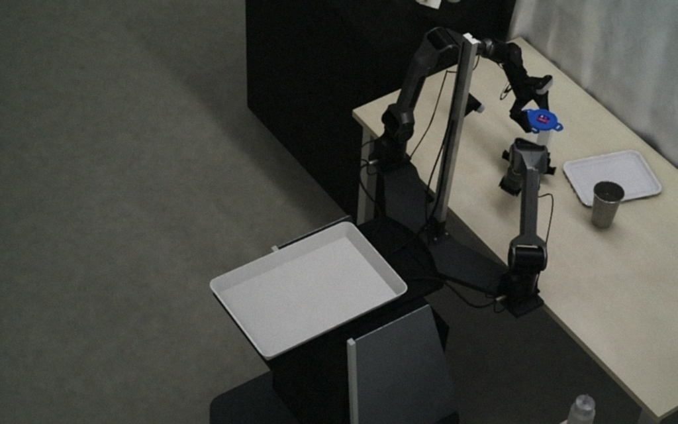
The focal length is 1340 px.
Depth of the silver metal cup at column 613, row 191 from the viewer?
12.6 ft

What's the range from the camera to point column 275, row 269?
12.0 ft

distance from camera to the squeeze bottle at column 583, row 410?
10.9 ft

